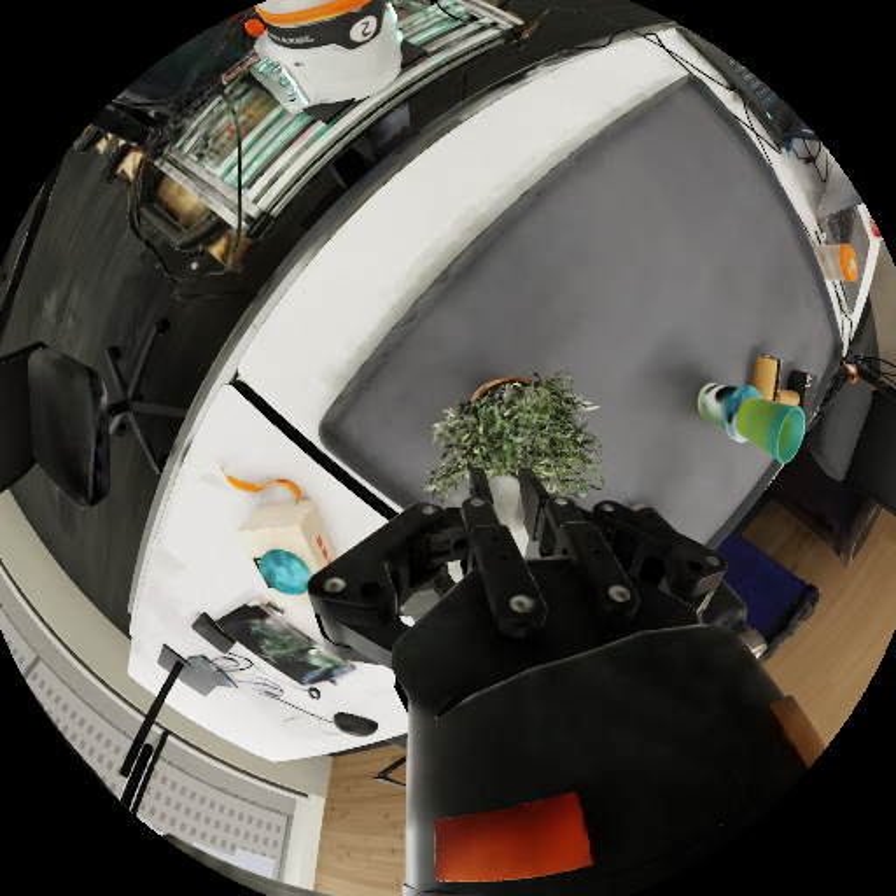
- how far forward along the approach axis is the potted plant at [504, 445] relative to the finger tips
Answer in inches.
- Roughly 3.1 inches.
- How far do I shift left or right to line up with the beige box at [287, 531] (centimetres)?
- Left by 21.0 centimetres.
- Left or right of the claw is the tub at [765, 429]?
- Right.
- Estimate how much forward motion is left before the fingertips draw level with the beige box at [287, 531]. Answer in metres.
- Roughly 0.150 metres.
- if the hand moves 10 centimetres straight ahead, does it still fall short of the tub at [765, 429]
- Nope.
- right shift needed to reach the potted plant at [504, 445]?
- Yep.
